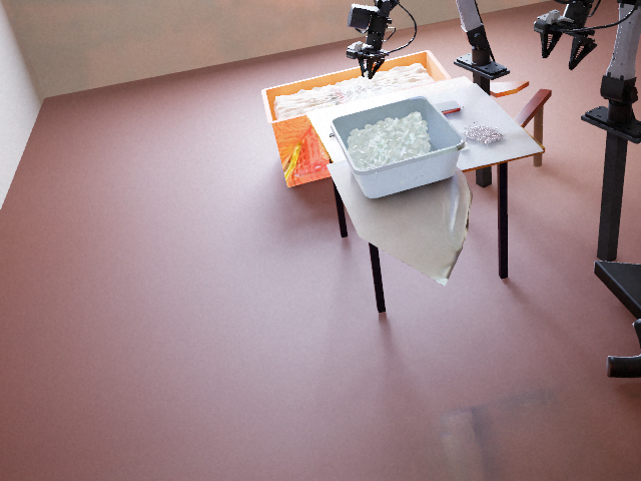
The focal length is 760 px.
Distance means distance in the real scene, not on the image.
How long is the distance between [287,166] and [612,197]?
128.2 cm

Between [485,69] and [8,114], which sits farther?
[8,114]

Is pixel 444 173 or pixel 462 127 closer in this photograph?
pixel 444 173

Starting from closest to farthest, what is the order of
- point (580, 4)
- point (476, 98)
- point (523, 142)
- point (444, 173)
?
point (580, 4), point (444, 173), point (523, 142), point (476, 98)

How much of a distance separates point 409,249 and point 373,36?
3.176 ft

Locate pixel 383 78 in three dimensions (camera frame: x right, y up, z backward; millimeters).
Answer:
(263, 680, -3198)

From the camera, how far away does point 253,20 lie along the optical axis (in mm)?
4278

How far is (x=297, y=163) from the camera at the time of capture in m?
3.063

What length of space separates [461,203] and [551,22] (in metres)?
0.484

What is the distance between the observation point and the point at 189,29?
4253 millimetres

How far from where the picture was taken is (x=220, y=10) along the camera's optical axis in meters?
4.221

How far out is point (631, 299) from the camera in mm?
2129

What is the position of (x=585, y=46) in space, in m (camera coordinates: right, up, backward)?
(0.637, 0.466, -1.828)

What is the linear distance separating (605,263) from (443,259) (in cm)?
75.2

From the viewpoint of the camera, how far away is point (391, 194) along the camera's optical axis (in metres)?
2.034

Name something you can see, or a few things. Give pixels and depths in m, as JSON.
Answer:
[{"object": "sheet", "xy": [402, 231], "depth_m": 1.888}, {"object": "tub", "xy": [418, 148], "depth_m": 2.062}]

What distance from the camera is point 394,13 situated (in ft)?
14.353

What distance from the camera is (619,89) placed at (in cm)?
206.5
